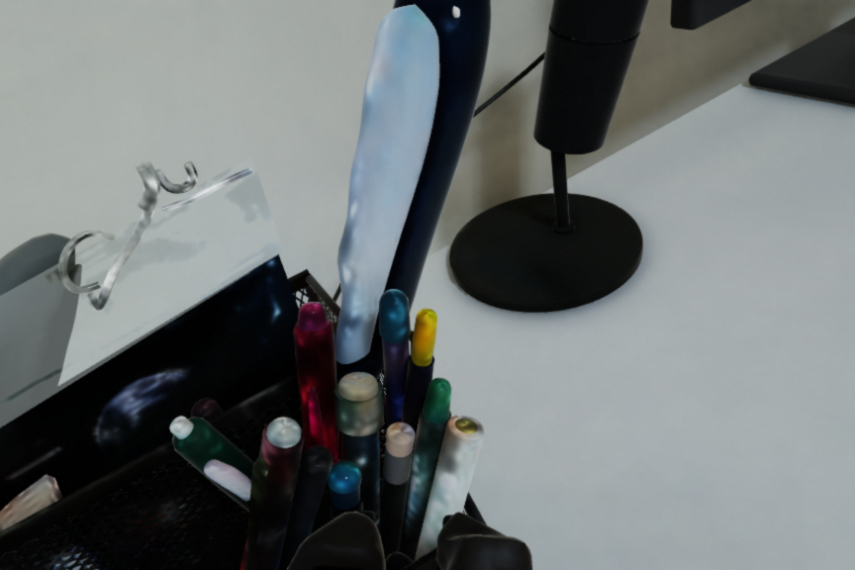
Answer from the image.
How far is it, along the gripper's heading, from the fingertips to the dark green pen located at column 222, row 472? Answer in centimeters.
1.8
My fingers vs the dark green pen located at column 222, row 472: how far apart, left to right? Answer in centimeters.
left 3.6
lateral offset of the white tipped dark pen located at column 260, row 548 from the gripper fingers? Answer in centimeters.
left 2.8
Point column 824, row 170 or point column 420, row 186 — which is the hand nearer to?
point column 420, row 186
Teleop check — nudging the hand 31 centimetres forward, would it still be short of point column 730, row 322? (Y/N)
N.
